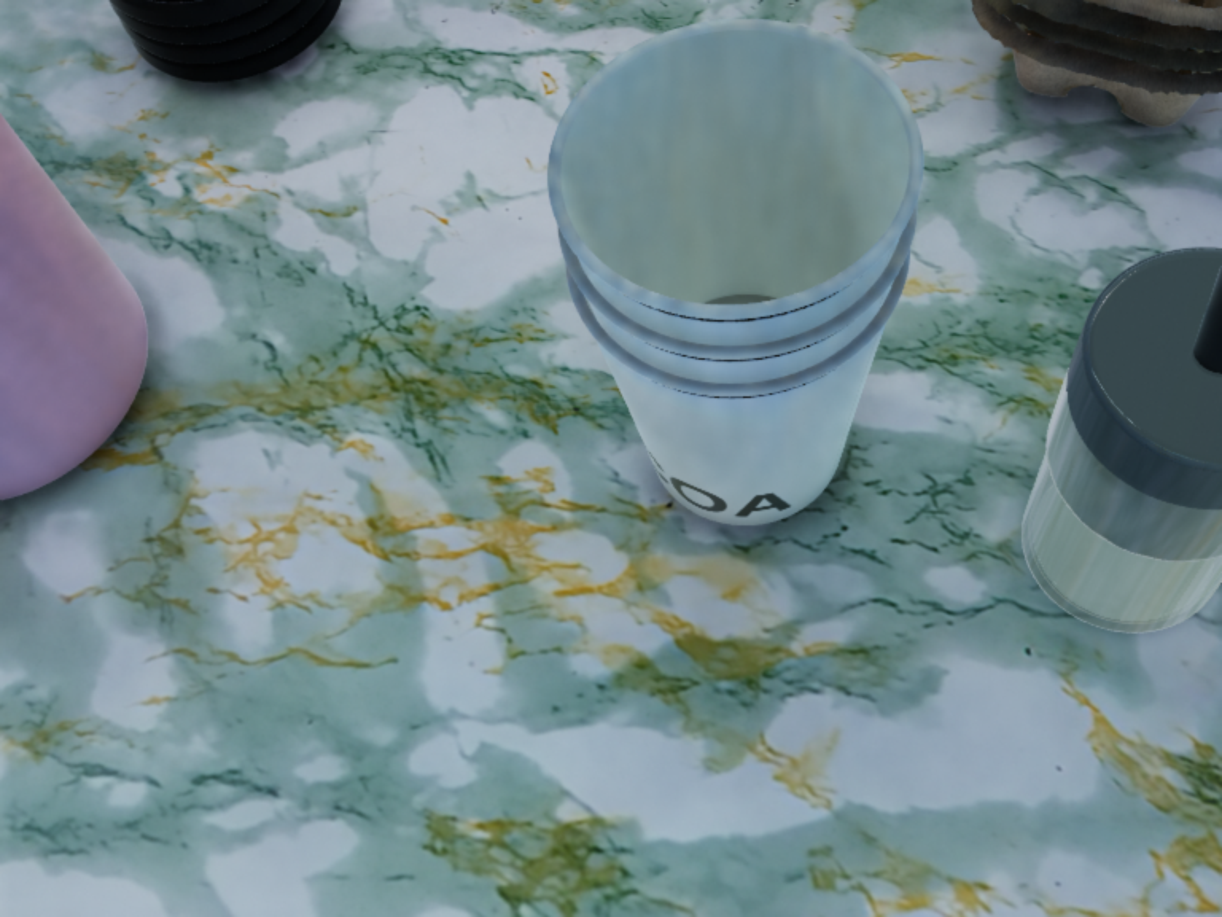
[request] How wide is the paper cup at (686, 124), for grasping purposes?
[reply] 3.4 inches.
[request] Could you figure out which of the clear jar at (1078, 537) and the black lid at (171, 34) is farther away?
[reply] The black lid.
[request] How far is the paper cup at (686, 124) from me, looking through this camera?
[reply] 14.7 inches.
